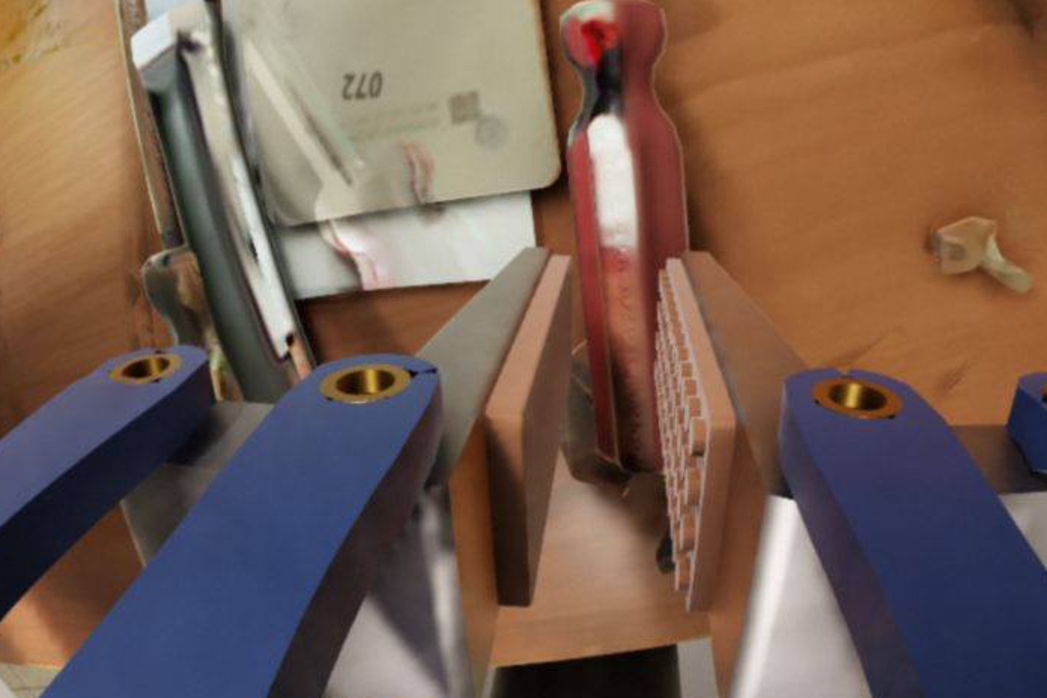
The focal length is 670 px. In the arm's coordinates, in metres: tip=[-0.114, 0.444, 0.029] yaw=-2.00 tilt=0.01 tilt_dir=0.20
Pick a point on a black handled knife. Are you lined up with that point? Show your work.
Black handled knife: at (236, 304)
Spot straight below the gripper: (615, 307)
Offset right in the picture ≈ -0.081 m
Offset up in the picture ≈ -0.006 m
Picture right, in the arm's axes = (cos(yaw), sin(yaw)) = (cos(-2.00), sin(-2.00)) = (-0.416, -0.909)
Picture up, in the arm's axes = (-sin(yaw), cos(yaw)) = (0.909, -0.416)
Move = offset right × picture right + offset up × picture up = -0.081 × (-0.416, -0.909) + (-0.006) × (0.909, -0.416) = (0.028, 0.076) m
New position = tip + move = (-0.114, 0.444) + (0.028, 0.076) = (-0.086, 0.520) m
Length of the move = √(0.028² + 0.076²) = 0.081 m
Lined up (within 0.02 m)? 0.081 ≥ 0.02, so no
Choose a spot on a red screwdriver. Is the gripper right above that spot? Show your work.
Red screwdriver: at (608, 157)
Spot straight below the gripper: (615, 307)
Offset right in the picture ≈ -0.001 m
Offset up in the picture ≈ 0.025 m
Picture right, in the arm's axes = (cos(yaw), sin(yaw)) = (cos(-2.00), sin(-2.00)) = (-0.416, -0.909)
Picture up, in the arm's axes = (-sin(yaw), cos(yaw)) = (0.909, -0.416)
Move = offset right × picture right + offset up × picture up = -0.001 × (-0.416, -0.909) + 0.025 × (0.909, -0.416) = (0.023, -0.009) m
New position = tip + move = (-0.114, 0.444) + (0.023, -0.009) = (-0.091, 0.435) m
Length of the move = √(0.023² + (-0.009)²) = 0.025 m
Lined up (within 0.02 m)? 0.025 ≥ 0.02, so no
